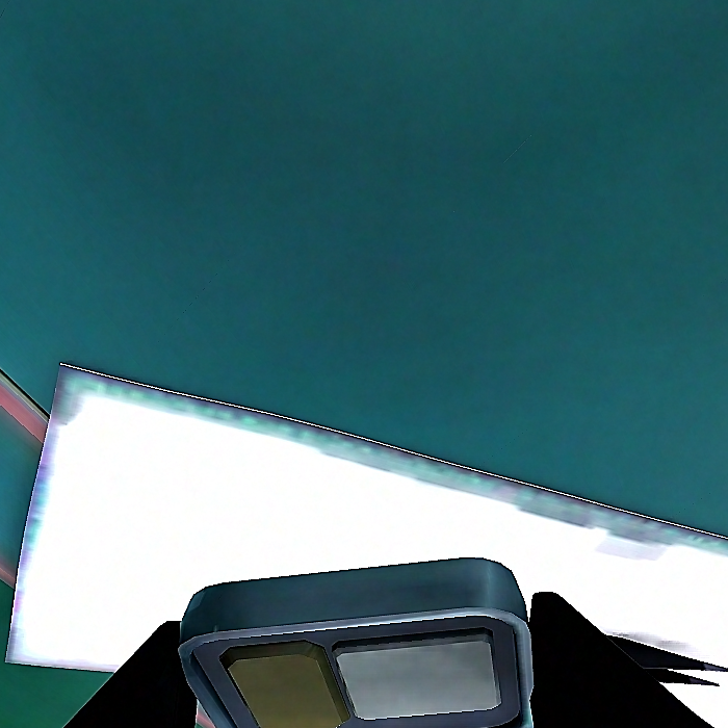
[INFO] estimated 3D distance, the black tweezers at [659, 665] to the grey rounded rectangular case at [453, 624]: 135 millimeters
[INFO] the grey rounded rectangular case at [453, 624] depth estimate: 100 millimeters
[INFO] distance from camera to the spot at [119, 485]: 171 millimeters
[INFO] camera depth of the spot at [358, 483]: 175 millimeters
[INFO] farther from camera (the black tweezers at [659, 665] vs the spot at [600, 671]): the black tweezers at [659, 665]
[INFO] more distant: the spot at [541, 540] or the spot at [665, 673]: the spot at [665, 673]
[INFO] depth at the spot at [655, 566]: 196 millimeters
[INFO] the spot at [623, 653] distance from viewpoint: 88 millimeters
